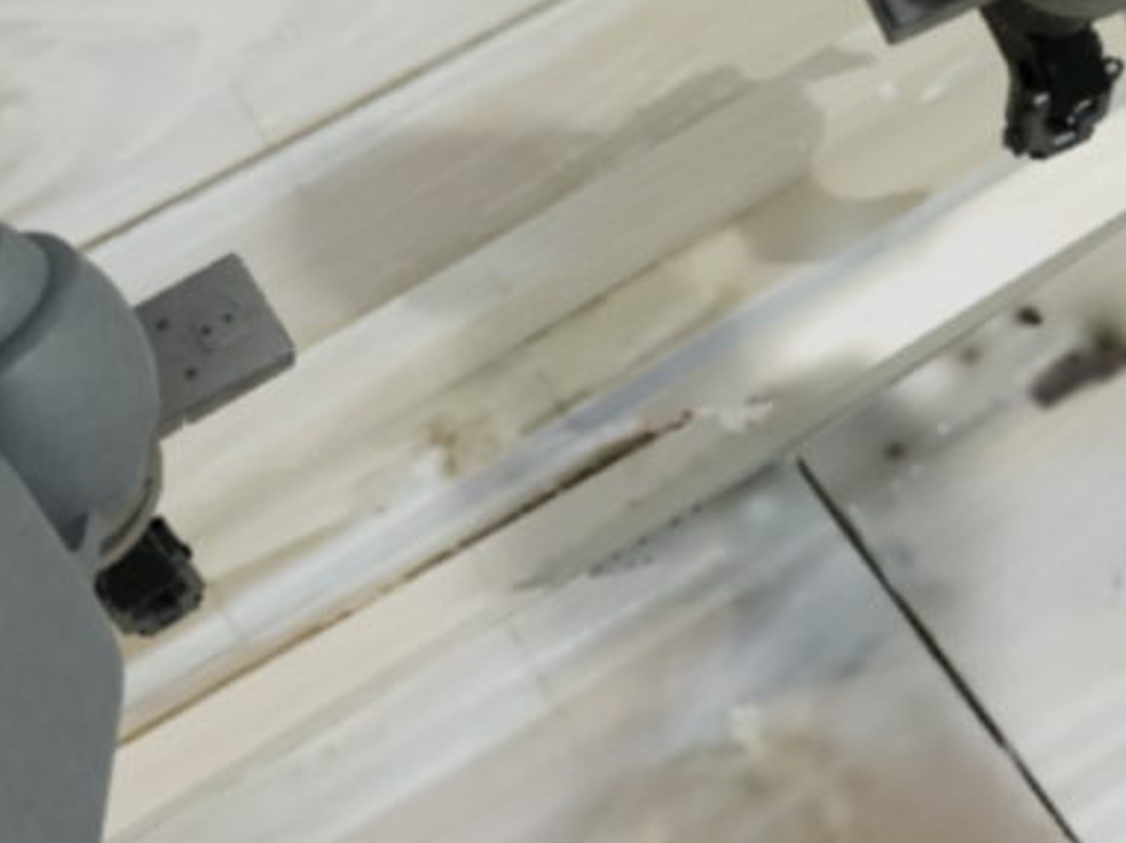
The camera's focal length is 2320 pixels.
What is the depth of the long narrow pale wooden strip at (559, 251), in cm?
105.5
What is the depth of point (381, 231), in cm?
110.3
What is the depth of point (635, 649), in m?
0.982
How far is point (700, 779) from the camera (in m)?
0.946
